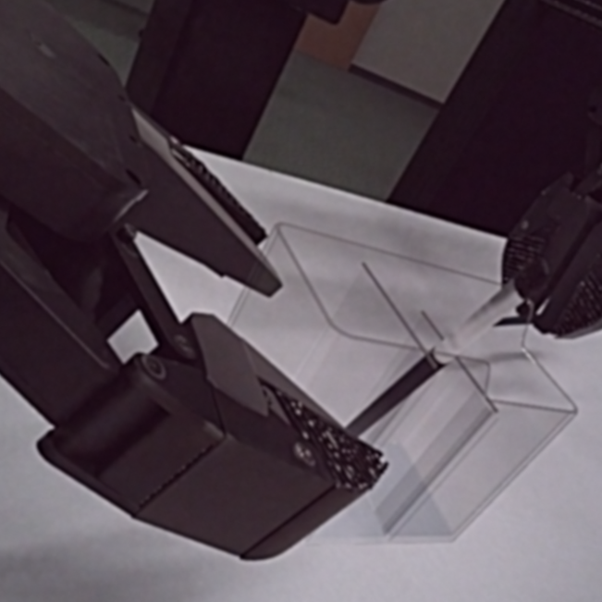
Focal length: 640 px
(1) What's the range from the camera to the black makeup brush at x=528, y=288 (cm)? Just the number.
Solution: 17.2
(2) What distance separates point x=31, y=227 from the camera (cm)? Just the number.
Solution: 14.1
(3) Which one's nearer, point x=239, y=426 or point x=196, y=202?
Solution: point x=239, y=426
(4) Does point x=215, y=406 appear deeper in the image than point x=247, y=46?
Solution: No
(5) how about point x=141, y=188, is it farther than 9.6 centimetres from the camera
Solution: Yes
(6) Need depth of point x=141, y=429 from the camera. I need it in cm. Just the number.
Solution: 11.1
